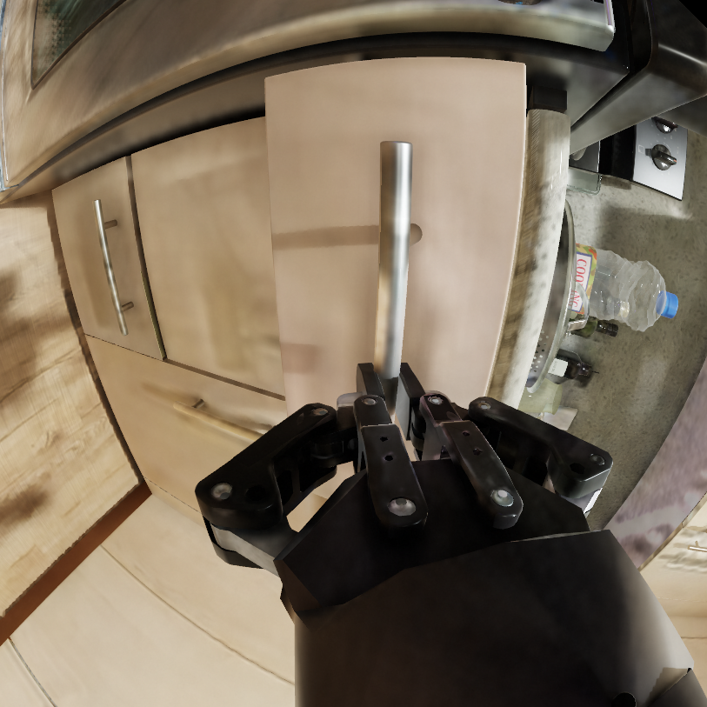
Q1. please estimate depth for the drawer at (112, 286)
Answer in cm.
A1. 39.9 cm

Q2. Tell me the distance from the viewpoint to the surface at (407, 467). Answer in cm.
A2. 8.7 cm

Q3. Estimate the real-world distance between the surface at (24, 197) and the cabinet door at (99, 677). Answer in cm.
A3. 99.0 cm

Q4. Determine whether the surface at (95, 203) is positioned farther from the camera than the surface at (618, 150).
A4. no

